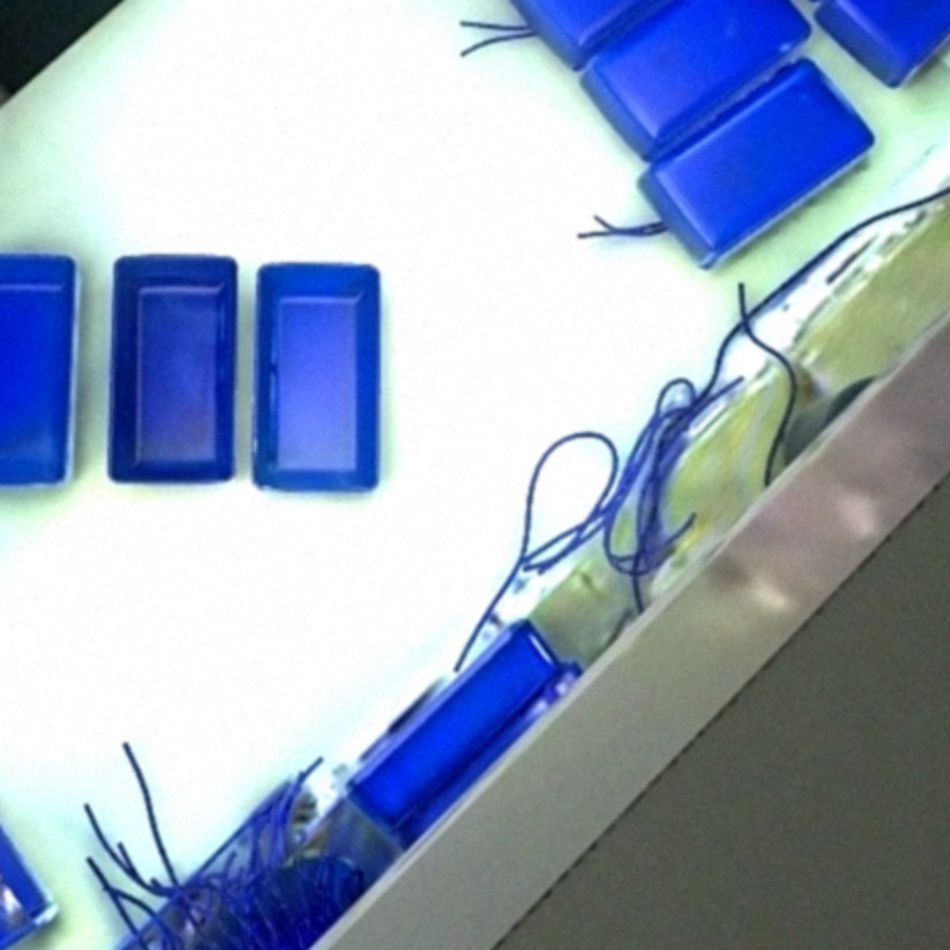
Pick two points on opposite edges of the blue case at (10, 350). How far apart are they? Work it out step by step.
True size ~ 14.3 cm
Opposite edges: (5, 485), (14, 254)
Size in pixels = sqrt((14 - 5)**2 + (485 - 254)**2) = 231 px
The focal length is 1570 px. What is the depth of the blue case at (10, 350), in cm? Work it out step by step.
Depth = focal length * true size / size in pixels = 1570 * 14.3 / 231 = 97.2 cm
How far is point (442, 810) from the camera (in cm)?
86.0
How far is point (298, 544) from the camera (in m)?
0.97
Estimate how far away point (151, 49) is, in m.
1.05
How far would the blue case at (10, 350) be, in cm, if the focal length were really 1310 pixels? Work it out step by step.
Depth = focal length * true size / size in pixels = 1310 * 14.3 / 231 = 81.1 cm
